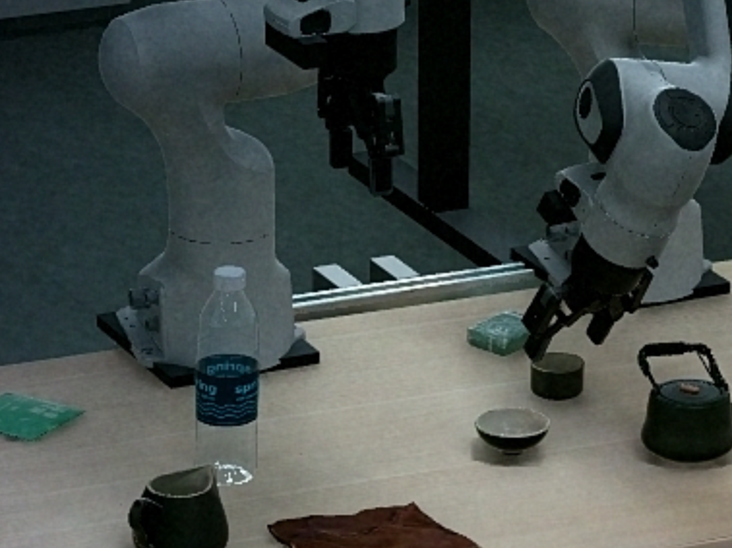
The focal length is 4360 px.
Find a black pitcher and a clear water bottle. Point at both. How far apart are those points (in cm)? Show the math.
Black pitcher: pixel (192, 514), depth ≈ 409.4 cm
Clear water bottle: pixel (219, 403), depth ≈ 426.0 cm
Offset across the image ≈ 10.4 cm
Depth offset = 426.0 − 409.4 = 16.6 cm
Total distance = √(offset across the image² + depth offset²) = √(10.4² + 16.6²) = 19.6 cm
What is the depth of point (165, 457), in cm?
435.9
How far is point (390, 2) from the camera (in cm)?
413.5
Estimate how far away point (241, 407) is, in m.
4.27
